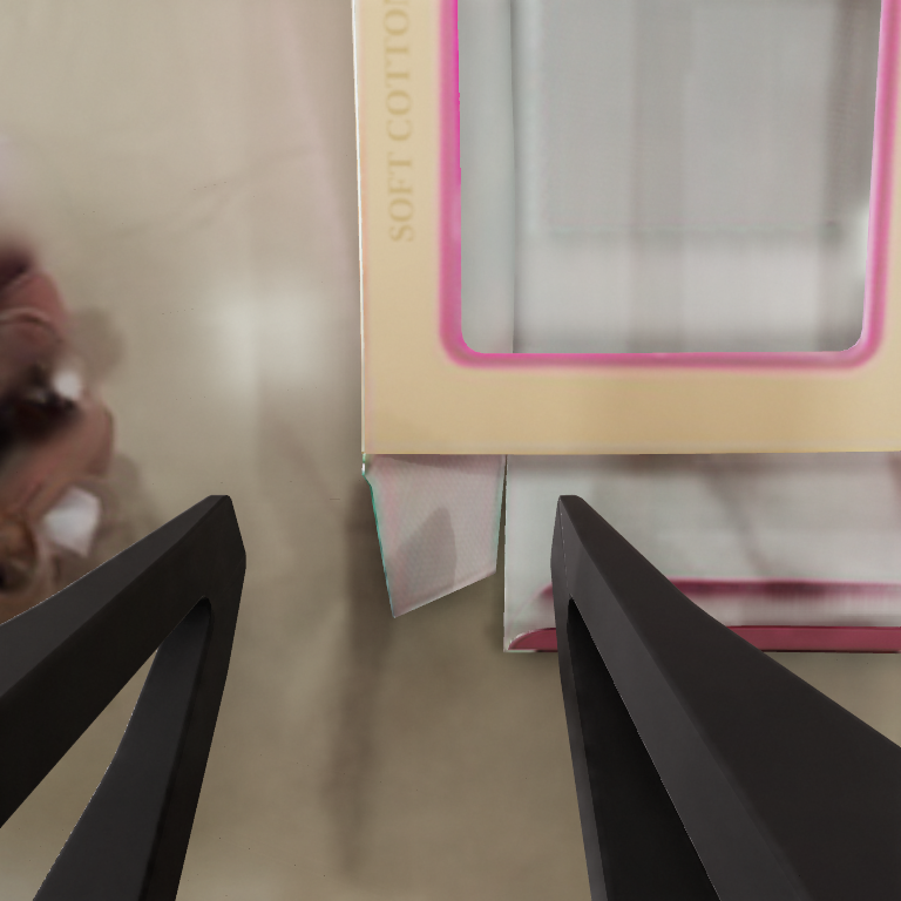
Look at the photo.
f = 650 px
Should you shift left or right to be lined up with the point at (632,376)? Format: JSON
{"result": "right"}
what sideways move puts the gripper in line with the point at (402,128) (mm)? Format: JSON Positive means right.
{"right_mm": 1}
How far forward of the tool tip is the point at (364,215), along the tool axis (mm)? Format: JSON
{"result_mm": 26}
How far in the gripper's pointing direction does the point at (632,376) lie beyond the fingertips (mm)? Format: JSON
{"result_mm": 14}
